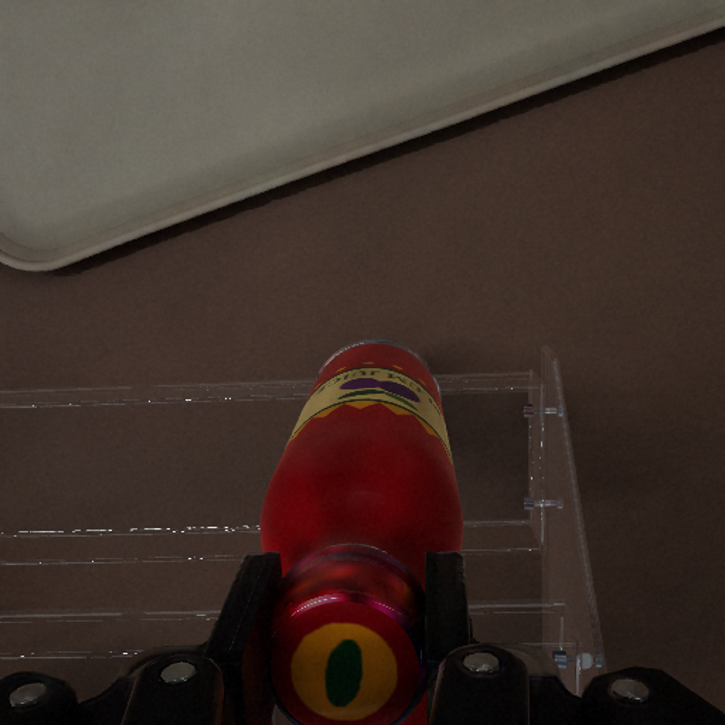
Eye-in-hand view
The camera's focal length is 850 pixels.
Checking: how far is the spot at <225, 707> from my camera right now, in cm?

Roughly 11.7 cm

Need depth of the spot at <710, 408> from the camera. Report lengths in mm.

Roughly 378 mm

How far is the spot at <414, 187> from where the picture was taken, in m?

Roughly 0.365 m

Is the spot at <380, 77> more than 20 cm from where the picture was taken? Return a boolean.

True

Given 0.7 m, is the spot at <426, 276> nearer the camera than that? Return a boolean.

True

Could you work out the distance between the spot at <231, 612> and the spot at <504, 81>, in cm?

Roughly 27.7 cm

